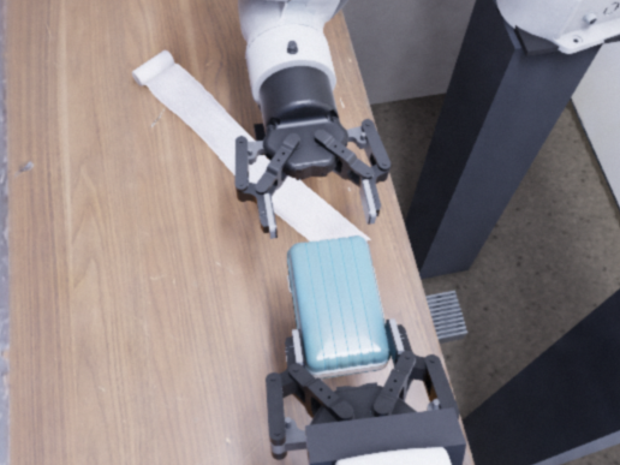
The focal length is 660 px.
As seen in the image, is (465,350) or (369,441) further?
(465,350)

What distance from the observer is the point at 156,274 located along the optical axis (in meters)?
0.75

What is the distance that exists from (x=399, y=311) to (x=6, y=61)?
62.1 cm

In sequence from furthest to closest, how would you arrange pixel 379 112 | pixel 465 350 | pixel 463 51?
pixel 379 112 → pixel 465 350 → pixel 463 51

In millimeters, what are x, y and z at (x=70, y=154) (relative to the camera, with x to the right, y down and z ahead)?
(-301, -98, 821)

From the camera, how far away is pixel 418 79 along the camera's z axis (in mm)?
1870

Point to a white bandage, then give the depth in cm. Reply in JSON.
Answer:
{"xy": [153, 75], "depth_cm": 86.0}

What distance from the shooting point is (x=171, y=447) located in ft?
2.20

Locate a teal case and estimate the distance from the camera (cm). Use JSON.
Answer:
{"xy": [350, 345], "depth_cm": 53.7}

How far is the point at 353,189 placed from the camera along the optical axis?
806 mm

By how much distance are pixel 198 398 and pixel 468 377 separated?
1032 mm

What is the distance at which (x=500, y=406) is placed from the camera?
124.2 centimetres

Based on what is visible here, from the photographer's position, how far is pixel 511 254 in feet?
5.66

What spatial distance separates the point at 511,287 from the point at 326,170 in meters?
1.19

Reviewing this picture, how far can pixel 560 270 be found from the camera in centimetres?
170.7

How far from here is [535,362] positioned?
1044mm

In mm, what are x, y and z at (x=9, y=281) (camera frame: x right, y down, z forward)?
(-341, 56, 746)

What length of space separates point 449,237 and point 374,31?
572mm

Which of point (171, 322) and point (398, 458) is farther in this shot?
point (171, 322)
